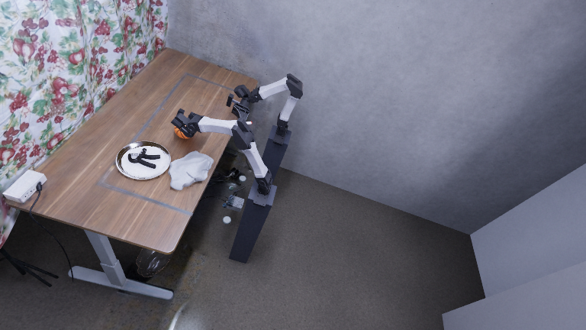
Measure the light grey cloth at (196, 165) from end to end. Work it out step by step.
Real size ≈ 25.3 cm
Endpoints: (170, 177), (213, 159)
Size in the image = √((213 − 170)² + (177 − 159)²) = 47 px
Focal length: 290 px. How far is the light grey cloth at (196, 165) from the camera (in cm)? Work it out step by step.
Depth = focal length × real size / size in the image = 290 × 25.3 / 47 = 156.1 cm
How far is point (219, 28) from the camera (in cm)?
206.7
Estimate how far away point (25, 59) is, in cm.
113.3
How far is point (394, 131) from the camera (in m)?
2.388
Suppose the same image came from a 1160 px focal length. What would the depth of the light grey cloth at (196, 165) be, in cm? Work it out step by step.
Depth = focal length × real size / size in the image = 1160 × 25.3 / 47 = 624.4 cm
